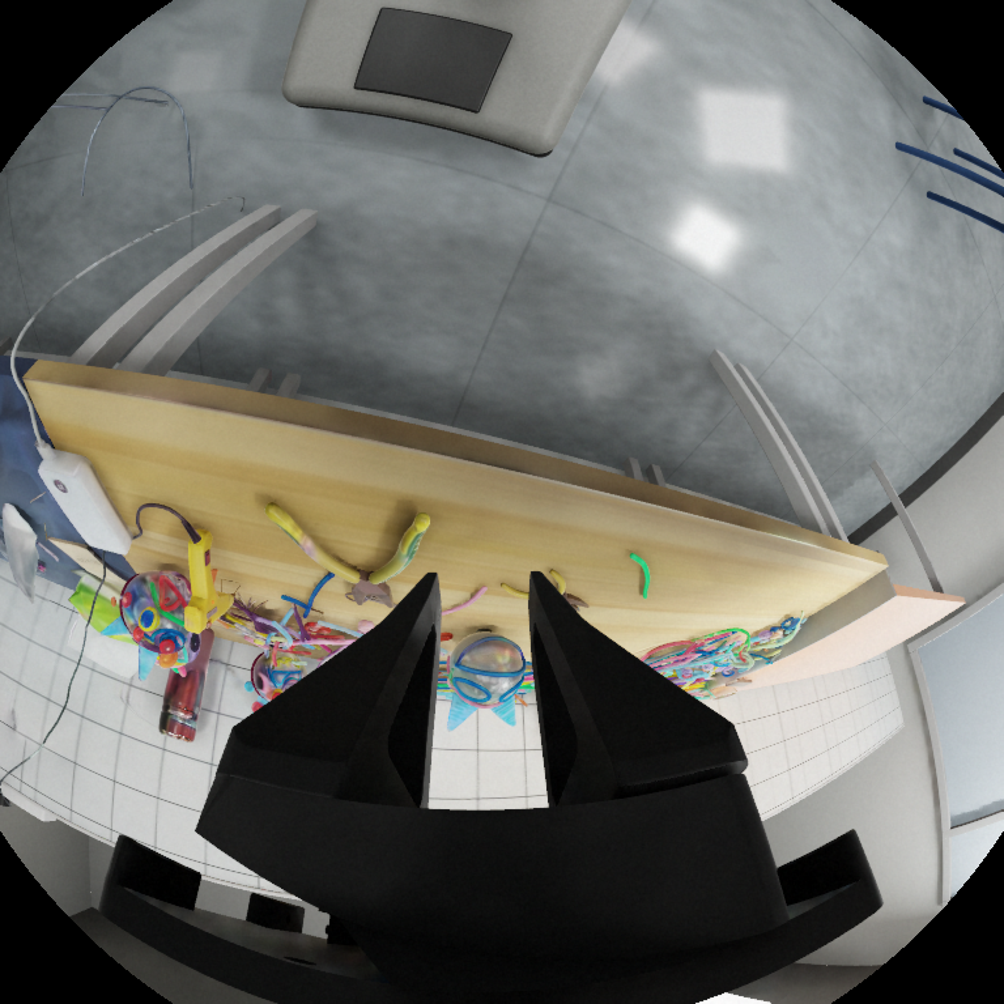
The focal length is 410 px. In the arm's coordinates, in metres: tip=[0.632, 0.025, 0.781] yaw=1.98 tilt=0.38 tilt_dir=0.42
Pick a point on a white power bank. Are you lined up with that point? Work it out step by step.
White power bank: at (84, 500)
Where the gripper would land: (486, 170)
Offset right in the image ≈ -0.396 m
Offset up in the image ≈ -0.099 m
Image right, in the arm's axes = (cos(yaw), sin(yaw)) = (cos(1.98), sin(1.98)) = (-0.398, 0.917)
Image up, in the arm's axes = (-sin(yaw), cos(yaw)) = (-0.917, -0.398)
Move = offset right × image right + offset up × image up = -0.396 × (-0.398, 0.917) + (-0.099) × (-0.917, -0.398) = (0.248, -0.324) m
Goal = tip + move = (0.632, 0.025) + (0.248, -0.324) = (0.880, -0.299) m
Length of the move = √(0.248² + (-0.324)²) = 0.408 m
Lined up (within 0.02 m)? 0.408 ≥ 0.02, so no
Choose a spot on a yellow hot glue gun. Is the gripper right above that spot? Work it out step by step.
Yellow hot glue gun: at (200, 544)
Where the gripper would land: (486, 170)
Offset right in the image ≈ -0.282 m
Offset up in the image ≈ -0.180 m
Image right, in the arm's axes = (cos(yaw), sin(yaw)) = (cos(1.98), sin(1.98)) = (-0.398, 0.917)
Image up, in the arm's axes = (-sin(yaw), cos(yaw)) = (-0.917, -0.398)
Move = offset right × image right + offset up × image up = -0.282 × (-0.398, 0.917) + (-0.180) × (-0.917, -0.398) = (0.277, -0.187) m
Goal = tip + move = (0.632, 0.025) + (0.277, -0.187) = (0.909, -0.162) m
Length of the move = √(0.277² + (-0.187)²) = 0.334 m
Lined up (within 0.02 m)? 0.334 ≥ 0.02, so no
